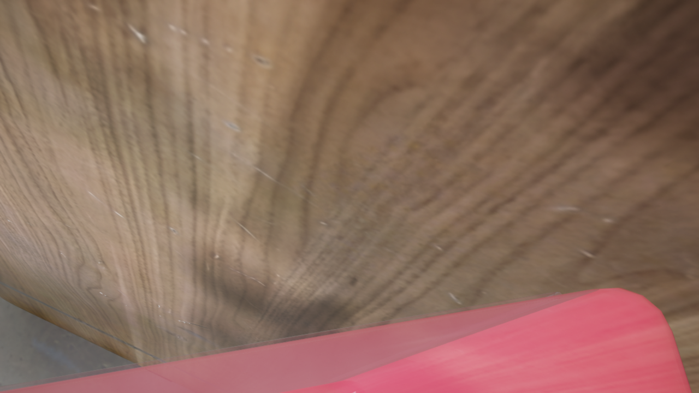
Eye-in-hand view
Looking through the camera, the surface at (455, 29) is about 0.146 m away.
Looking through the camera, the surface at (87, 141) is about 0.302 m away.
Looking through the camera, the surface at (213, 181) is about 0.281 m away.
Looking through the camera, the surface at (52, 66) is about 0.249 m away.
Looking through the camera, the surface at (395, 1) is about 0.147 m away.
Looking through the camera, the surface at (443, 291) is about 0.282 m away.
